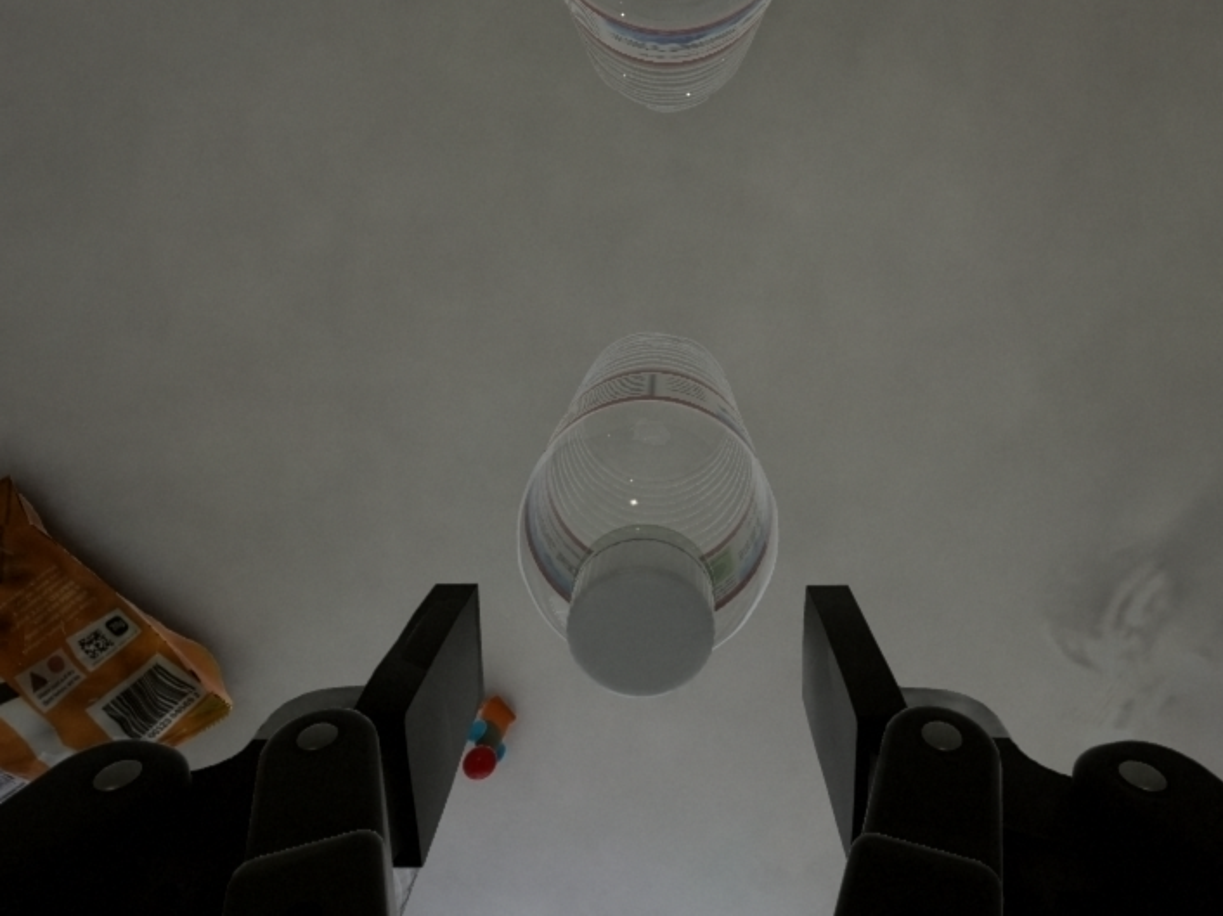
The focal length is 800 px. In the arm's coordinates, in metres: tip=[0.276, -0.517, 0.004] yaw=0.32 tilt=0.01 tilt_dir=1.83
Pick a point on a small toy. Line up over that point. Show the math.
Small toy: at (494, 748)
Spot straight below the gripper: (643, 601)
Error right in the picture ≈ -0.070 m
Error up in the picture ≈ -0.153 m
Picture right, in the arm's axes = (cos(yaw), sin(yaw)) = (cos(0.32), sin(0.32)) = (0.949, 0.315)
Picture up, in the arm's axes = (-sin(yaw), cos(yaw)) = (-0.315, 0.949)
Move = error right × picture right + error up × picture up = -0.070 × (0.949, 0.315) + (-0.153) × (-0.315, 0.949) = (-0.018, -0.167) m
Goal = tip + move = (0.276, -0.517) + (-0.018, -0.167) = (0.258, -0.684) m
Length of the move = √((-0.018)² + (-0.167)²) = 0.168 m
Lined up already (within 0.02 m)? 0.168 ≥ 0.02, so no
